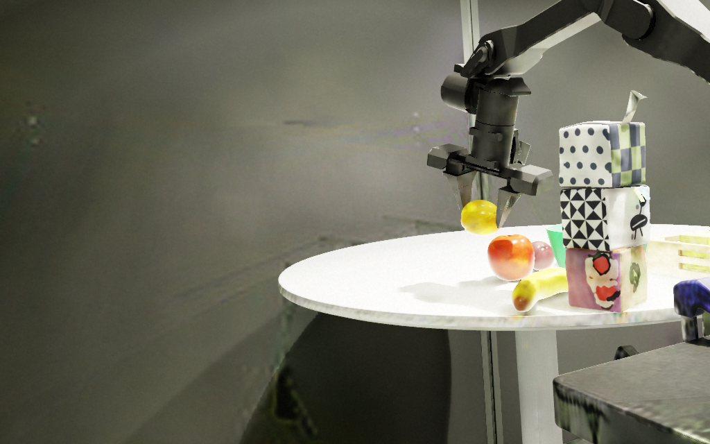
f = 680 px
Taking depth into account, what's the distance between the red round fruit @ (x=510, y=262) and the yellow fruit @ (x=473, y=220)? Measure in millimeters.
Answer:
Approximately 122 millimeters
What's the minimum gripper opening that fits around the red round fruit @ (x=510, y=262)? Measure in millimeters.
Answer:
Approximately 75 millimeters
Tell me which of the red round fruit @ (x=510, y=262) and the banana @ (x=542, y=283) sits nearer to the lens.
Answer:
The banana
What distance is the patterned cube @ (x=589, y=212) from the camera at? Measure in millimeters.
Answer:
Approximately 867 millimeters
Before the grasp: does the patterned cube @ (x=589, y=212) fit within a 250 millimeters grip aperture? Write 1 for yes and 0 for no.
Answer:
1
